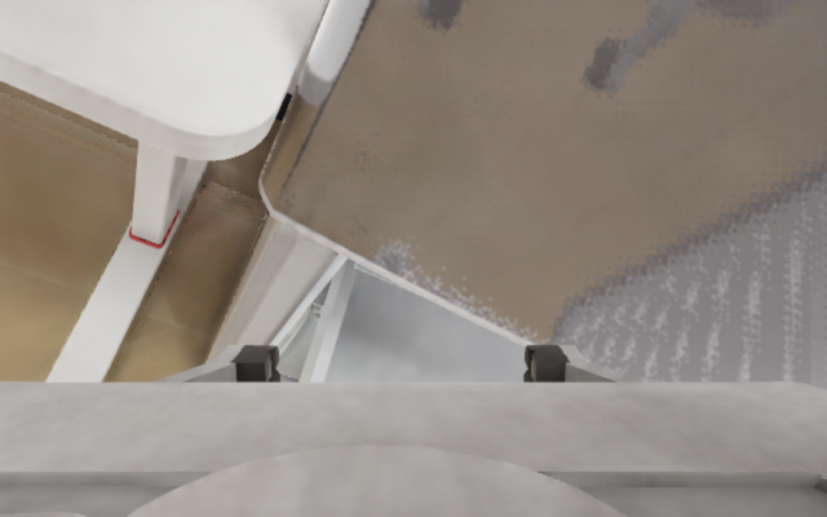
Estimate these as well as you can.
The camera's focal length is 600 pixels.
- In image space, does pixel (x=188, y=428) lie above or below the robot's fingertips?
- In the 2D image, pixel (x=188, y=428) is below the robot's fingertips.
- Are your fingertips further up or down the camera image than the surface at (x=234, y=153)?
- In the camera image, the fingertips appear further down.
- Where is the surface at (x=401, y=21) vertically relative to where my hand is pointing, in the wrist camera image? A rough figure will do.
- Go 10 centimetres up.
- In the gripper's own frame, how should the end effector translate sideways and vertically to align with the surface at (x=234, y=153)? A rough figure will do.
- To center the surface at (x=234, y=153) on the tool axis, the gripper moves 6 centimetres to the left and 6 centimetres up.
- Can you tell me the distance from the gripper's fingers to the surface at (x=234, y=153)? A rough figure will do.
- Estimated at 10 centimetres.
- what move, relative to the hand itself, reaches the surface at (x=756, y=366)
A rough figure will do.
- Move the gripper 17 centimetres to the right, 4 centimetres down and 9 centimetres forward.
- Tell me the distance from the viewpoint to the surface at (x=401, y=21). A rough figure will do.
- About 18 centimetres.
